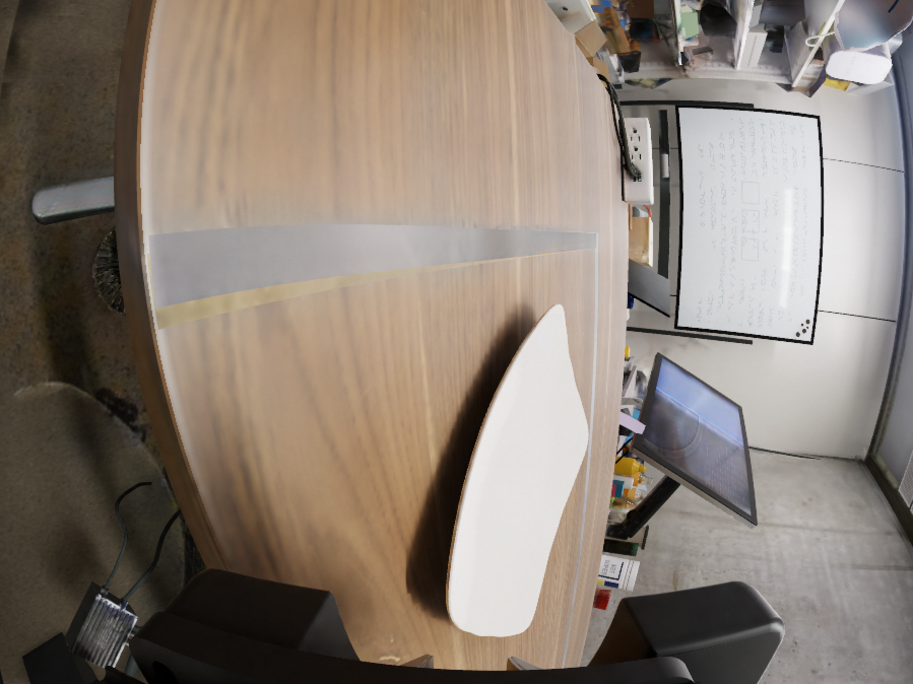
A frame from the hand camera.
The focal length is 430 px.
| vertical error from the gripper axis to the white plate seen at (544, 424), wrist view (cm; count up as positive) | 2.5 |
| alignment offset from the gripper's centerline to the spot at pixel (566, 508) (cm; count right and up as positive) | [10.5, -11.9] |
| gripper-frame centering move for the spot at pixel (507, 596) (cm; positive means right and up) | [2.4, -9.0] |
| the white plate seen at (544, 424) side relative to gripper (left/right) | right |
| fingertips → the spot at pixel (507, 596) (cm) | 17.2 |
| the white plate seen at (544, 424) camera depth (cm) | 32.9 |
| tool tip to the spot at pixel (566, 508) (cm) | 36.5 |
